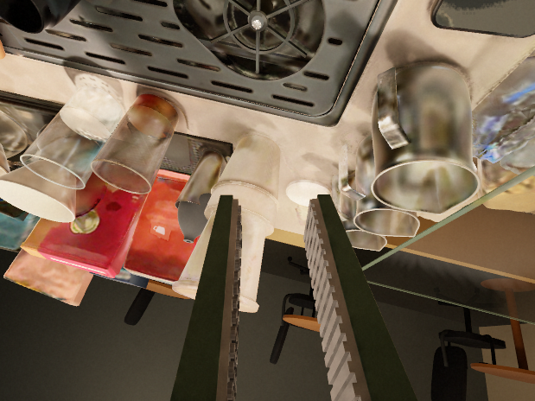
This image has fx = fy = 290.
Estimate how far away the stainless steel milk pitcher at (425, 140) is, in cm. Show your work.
Physical span ~ 12.2 cm
Edge pixels: (425, 213), (427, 64)
Span in pixels = sqrt((427 - 425)**2 + (213 - 64)**2) = 149 px
Depth = focal length * physical span / span in pixels = 290 * 12.2 / 149 = 23.7 cm
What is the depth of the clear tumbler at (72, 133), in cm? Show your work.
Physical span ~ 12.8 cm
Edge pixels: (47, 180), (97, 88)
Span in pixels = sqrt((97 - 47)**2 + (180 - 88)**2) = 105 px
Depth = focal length * physical span / span in pixels = 290 * 12.8 / 105 = 35.4 cm
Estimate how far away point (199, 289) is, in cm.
7.6
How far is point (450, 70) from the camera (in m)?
0.229
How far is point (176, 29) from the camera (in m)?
0.263
